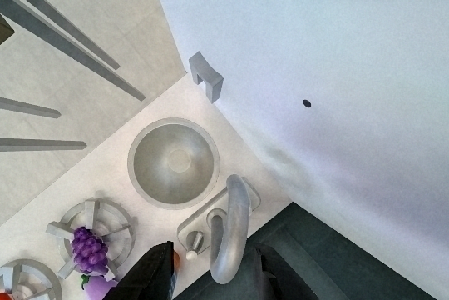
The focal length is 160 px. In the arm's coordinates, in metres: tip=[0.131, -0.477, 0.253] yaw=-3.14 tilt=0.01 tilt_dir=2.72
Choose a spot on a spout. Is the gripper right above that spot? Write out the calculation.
Spout: at (223, 251)
Going straight down, the gripper lands at: (212, 187)
Offset right in the picture ≈ 0.008 m
Offset up in the picture ≈ -0.009 m
Picture right, in the arm's axes = (cos(yaw), sin(yaw)) = (cos(-3.14), sin(-3.14)) = (-1.000, -0.002)
Picture up, in the arm's axes = (-sin(yaw), cos(yaw)) = (0.002, -1.000)
Move = offset right × picture right + offset up × picture up = 0.008 × (-1.000, -0.002) + (-0.009) × (0.002, -1.000) = (-0.008, 0.009) m
Goal = tip + move = (0.131, -0.477) + (-0.008, 0.009) = (0.123, -0.468) m
Length of the move = √((-0.008)² + 0.009²) = 0.012 m
Lined up (within 0.02 m)? 0.012 < 0.02, so yes
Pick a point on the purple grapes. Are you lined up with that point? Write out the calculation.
Purple grapes: at (87, 260)
Going straight down, the gripper lands at: (212, 187)
Offset right in the picture ≈ -0.179 m
Offset up in the picture ≈ -0.088 m
Picture right, in the arm's axes = (cos(yaw), sin(yaw)) = (cos(-3.14), sin(-3.14)) = (-1.000, -0.002)
Picture up, in the arm's axes = (-sin(yaw), cos(yaw)) = (0.002, -1.000)
Move = offset right × picture right + offset up × picture up = -0.179 × (-1.000, -0.002) + (-0.088) × (0.002, -1.000) = (0.179, 0.088) m
Goal = tip + move = (0.131, -0.477) + (0.179, 0.088) = (0.310, -0.389) m
Length of the move = √(0.179² + 0.088²) = 0.199 m
Lined up (within 0.02 m)? 0.199 ≥ 0.02, so no
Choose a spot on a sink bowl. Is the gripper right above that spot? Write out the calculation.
Sink bowl: at (155, 160)
Going straight down, the gripper lands at: (212, 187)
Offset right in the picture ≈ -0.119 m
Offset up in the picture ≈ 0.045 m
Picture right, in the arm's axes = (cos(yaw), sin(yaw)) = (cos(-3.14), sin(-3.14)) = (-1.000, -0.002)
Picture up, in the arm's axes = (-sin(yaw), cos(yaw)) = (0.002, -1.000)
Move = offset right × picture right + offset up × picture up = -0.119 × (-1.000, -0.002) + 0.045 × (0.002, -1.000) = (0.119, -0.045) m
Goal = tip + move = (0.131, -0.477) + (0.119, -0.045) = (0.250, -0.522) m
Length of the move = √(0.119² + (-0.045)²) = 0.127 m
Lined up (within 0.02 m)? 0.127 ≥ 0.02, so no
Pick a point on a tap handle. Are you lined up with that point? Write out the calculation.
Tap handle: at (191, 247)
Going straight down, the gripper lands at: (212, 187)
Offset right in the picture ≈ -0.031 m
Offset up in the picture ≈ -0.073 m
Picture right, in the arm's axes = (cos(yaw), sin(yaw)) = (cos(-3.14), sin(-3.14)) = (-1.000, -0.002)
Picture up, in the arm's axes = (-sin(yaw), cos(yaw)) = (0.002, -1.000)
Move = offset right × picture right + offset up × picture up = -0.031 × (-1.000, -0.002) + (-0.073) × (0.002, -1.000) = (0.031, 0.073) m
Goal = tip + move = (0.131, -0.477) + (0.031, 0.073) = (0.162, -0.404) m
Length of the move = √(0.031² + 0.073²) = 0.079 m
Lined up (within 0.02 m)? 0.079 ≥ 0.02, so no
